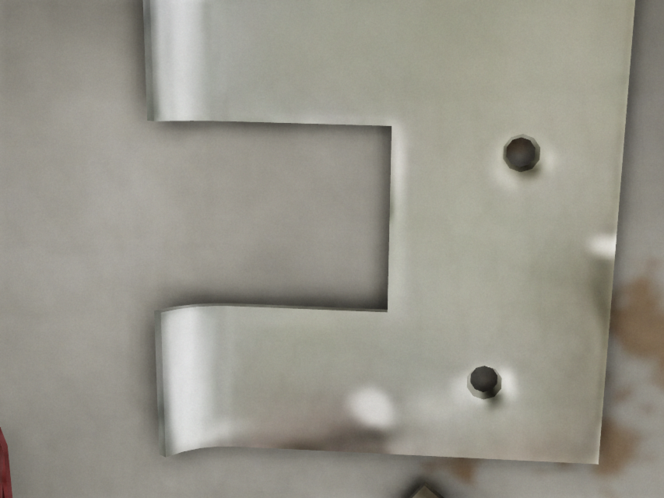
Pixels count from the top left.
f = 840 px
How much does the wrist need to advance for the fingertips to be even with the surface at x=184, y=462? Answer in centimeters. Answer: 3.2
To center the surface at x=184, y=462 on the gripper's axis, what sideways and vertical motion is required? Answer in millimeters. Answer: left by 29; down by 11
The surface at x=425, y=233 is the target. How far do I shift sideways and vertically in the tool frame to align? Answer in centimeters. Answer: right by 0.1; up by 1.8
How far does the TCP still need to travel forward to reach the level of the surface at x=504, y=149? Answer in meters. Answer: 0.028
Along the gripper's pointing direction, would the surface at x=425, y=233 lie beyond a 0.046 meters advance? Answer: no
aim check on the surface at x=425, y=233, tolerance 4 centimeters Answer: yes
